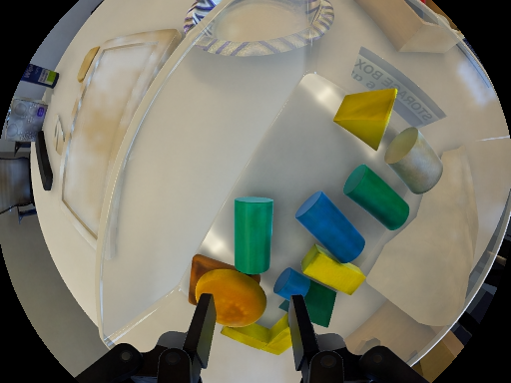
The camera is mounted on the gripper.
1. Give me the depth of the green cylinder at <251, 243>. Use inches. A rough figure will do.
Roughly 5 in from the viewpoint.
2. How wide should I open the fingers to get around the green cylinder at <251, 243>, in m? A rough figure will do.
That'd be about 0.03 m.
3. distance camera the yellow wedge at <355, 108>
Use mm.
Maybe 118 mm.
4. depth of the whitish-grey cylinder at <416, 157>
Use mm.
I'd say 96 mm.
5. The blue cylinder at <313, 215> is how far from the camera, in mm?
123 mm.
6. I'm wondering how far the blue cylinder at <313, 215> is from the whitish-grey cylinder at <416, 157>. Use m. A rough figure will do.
My estimate is 0.10 m.
